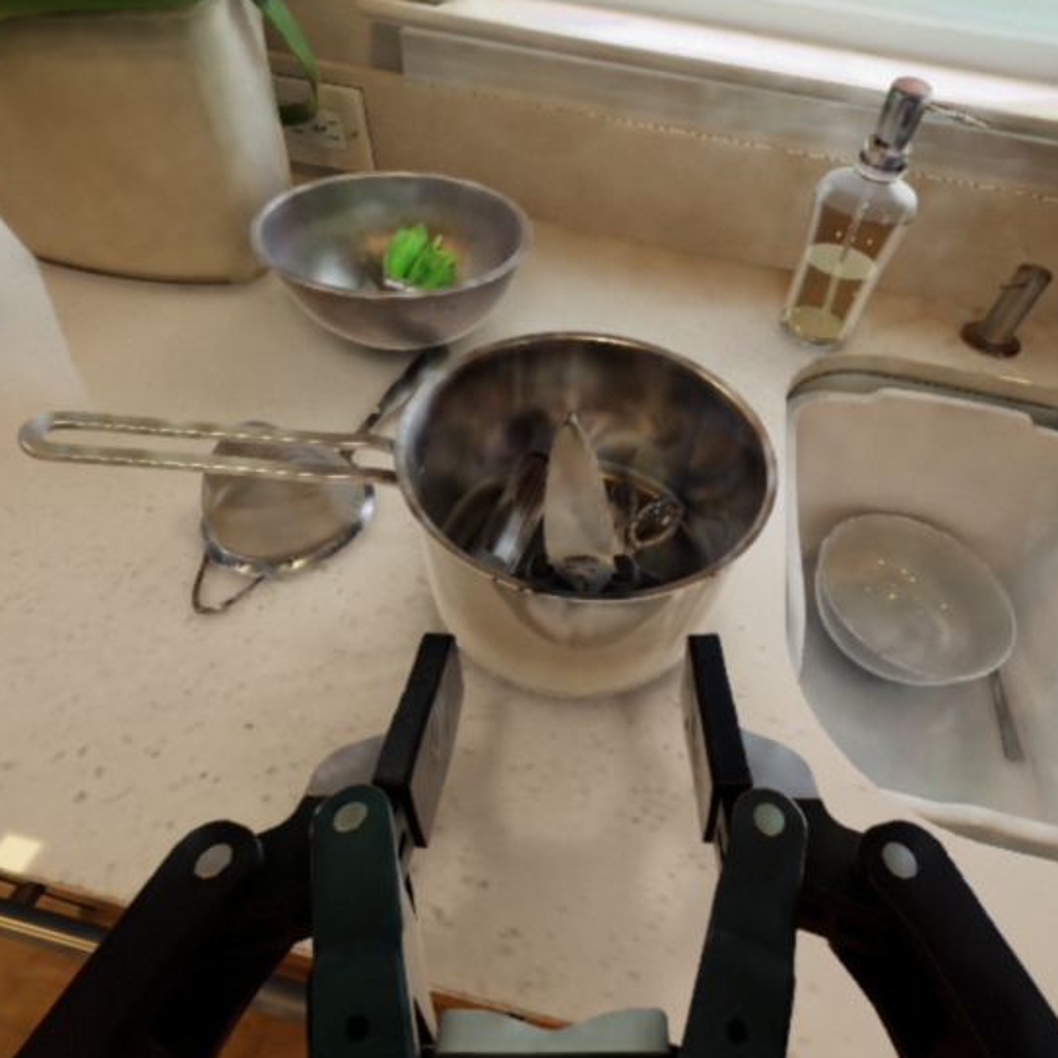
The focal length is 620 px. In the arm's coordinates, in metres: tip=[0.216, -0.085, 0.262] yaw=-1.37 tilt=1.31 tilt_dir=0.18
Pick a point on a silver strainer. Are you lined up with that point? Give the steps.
Silver strainer: pixel (288, 527)
Where the gripper would land if it went straight down: (546, 835)
Gap right in the image ≈ -0.147 m
Gap up in the image ≈ 0.139 m
Image right, in the arm's axes = (cos(yaw), sin(yaw)) = (cos(-1.37), sin(-1.37)) = (0.199, -0.980)
Image up, in the arm's axes = (-sin(yaw), cos(yaw)) = (0.980, 0.199)
Move = gap right * image right + gap up * image up = -0.147 * (0.199, -0.980) + 0.139 * (0.980, 0.199) = (0.107, 0.172) m
Target = tip + move = (0.216, -0.085) + (0.107, 0.172) = (0.323, 0.087) m
Distance to move = sqrt(0.107^2 + 0.172^2) = 0.203 m
Lined up (within 0.02 m)? 0.203 >= 0.02, so no
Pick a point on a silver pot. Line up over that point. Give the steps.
Silver pot: pixel (661, 447)
Where the gripper would land if it went straight down: (546, 835)
Gap right in the image ≈ 0.055 m
Gap up in the image ≈ 0.202 m
Image right, in the arm's axes = (cos(yaw), sin(yaw)) = (cos(-1.37), sin(-1.37)) = (0.199, -0.980)
Image up, in the arm's axes = (-sin(yaw), cos(yaw)) = (0.980, 0.199)
Move = gap right * image right + gap up * image up = 0.055 * (0.199, -0.980) + 0.202 * (0.980, 0.199) = (0.209, -0.014) m
Target = tip + move = (0.216, -0.085) + (0.209, -0.014) = (0.425, -0.099) m
Distance to move = sqrt(0.209^2 + (-0.014)^2) = 0.209 m
Lined up to begin with (within 0.02 m)? 0.209 >= 0.02, so no
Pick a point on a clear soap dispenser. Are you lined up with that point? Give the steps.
Clear soap dispenser: pixel (853, 206)
Where the gripper would land if it went straight down: (546, 835)
Gap right in the image ≈ 0.195 m
Gap up in the image ≈ 0.391 m
Image right, in the arm's axes = (cos(yaw), sin(yaw)) = (cos(-1.37), sin(-1.37)) = (0.199, -0.980)
Image up, in the arm's axes = (-sin(yaw), cos(yaw)) = (0.980, 0.199)
Move = gap right * image right + gap up * image up = 0.195 * (0.199, -0.980) + 0.391 * (0.980, 0.199) = (0.422, -0.113) m
Target = tip + move = (0.216, -0.085) + (0.422, -0.113) = (0.638, -0.198) m
Distance to move = sqrt(0.422^2 + (-0.113)^2) = 0.437 m
Lined up (within 0.02 m)? 0.437 >= 0.02, so no
